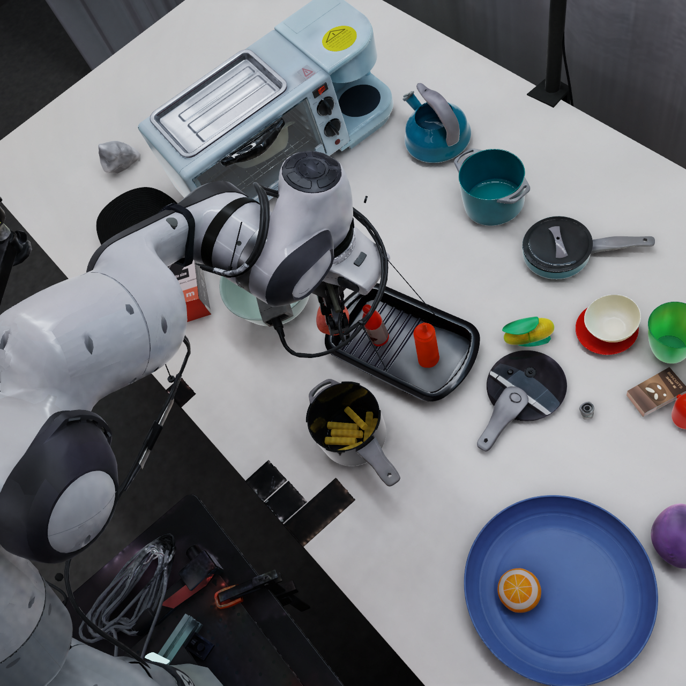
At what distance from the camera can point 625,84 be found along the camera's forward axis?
1.683m

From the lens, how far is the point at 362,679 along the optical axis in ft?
5.978

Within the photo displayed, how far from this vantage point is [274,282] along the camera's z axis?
2.914 ft

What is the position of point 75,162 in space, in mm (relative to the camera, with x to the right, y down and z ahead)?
(-584, -396, 1731)

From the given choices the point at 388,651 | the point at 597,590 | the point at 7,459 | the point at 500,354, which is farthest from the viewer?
the point at 388,651

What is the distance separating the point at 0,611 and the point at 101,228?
1019mm

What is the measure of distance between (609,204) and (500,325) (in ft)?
0.974

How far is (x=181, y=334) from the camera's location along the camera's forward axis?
2.448 ft

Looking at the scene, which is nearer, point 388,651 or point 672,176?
point 672,176

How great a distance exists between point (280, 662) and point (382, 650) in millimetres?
749

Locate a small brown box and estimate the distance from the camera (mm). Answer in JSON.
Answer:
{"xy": [672, 386], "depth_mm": 1172}

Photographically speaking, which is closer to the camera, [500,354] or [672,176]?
[500,354]

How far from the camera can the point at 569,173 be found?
4.655 ft

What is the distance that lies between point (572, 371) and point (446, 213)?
0.385 meters

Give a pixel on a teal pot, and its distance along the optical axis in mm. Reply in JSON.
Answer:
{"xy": [489, 174], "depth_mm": 1435}

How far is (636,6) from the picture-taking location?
1516 mm

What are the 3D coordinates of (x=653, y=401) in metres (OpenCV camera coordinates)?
(0.458, 0.086, 1.168)

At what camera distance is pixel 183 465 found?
7.190 feet

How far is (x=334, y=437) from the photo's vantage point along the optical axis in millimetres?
1276
